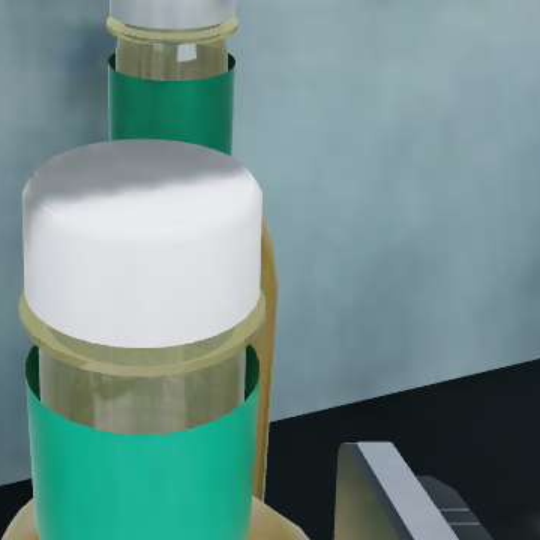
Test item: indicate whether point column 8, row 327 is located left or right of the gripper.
Left
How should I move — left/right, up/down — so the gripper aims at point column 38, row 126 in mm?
28 millimetres left; 41 millimetres up
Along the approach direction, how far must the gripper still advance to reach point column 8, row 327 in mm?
~200 millimetres
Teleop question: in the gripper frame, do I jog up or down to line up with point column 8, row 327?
Down
